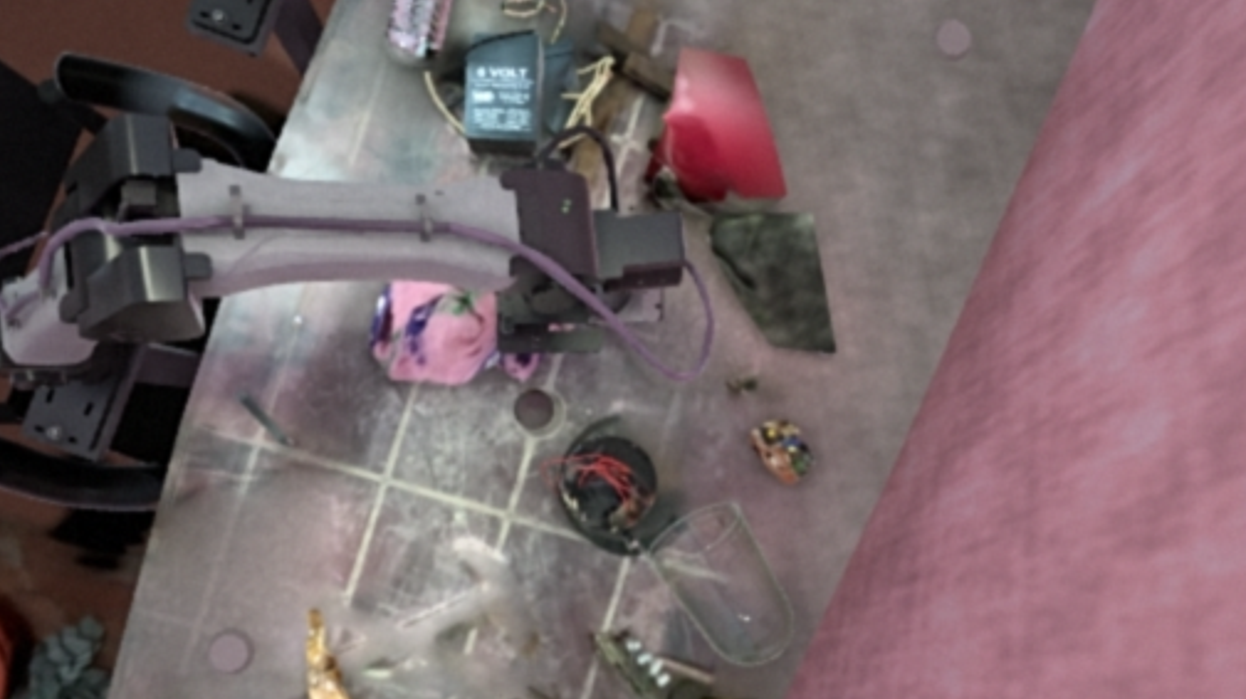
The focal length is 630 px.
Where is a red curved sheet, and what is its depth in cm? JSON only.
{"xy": [713, 179], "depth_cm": 64.0}
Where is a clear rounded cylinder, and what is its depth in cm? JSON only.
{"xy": [705, 576], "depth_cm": 60.5}
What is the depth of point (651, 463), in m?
0.686
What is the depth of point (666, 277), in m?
0.485
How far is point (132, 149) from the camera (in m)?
0.301
